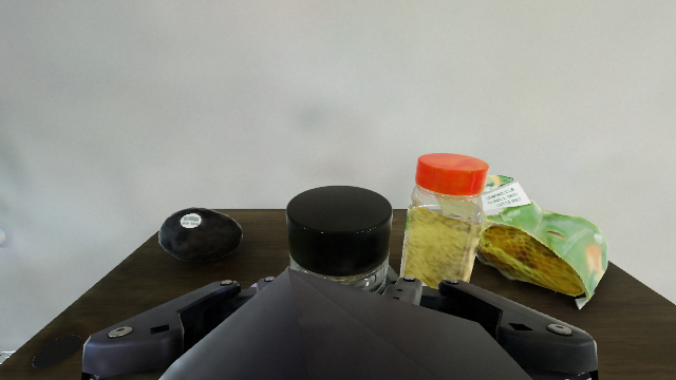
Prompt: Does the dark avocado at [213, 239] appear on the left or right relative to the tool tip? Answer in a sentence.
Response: To line up with the dark avocado at [213, 239], the gripper must shift left.

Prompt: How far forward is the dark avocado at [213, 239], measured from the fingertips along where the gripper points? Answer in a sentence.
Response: Along the gripper's pointing direction, the dark avocado at [213, 239] lies ahead of the fingertips by 0.129 m.

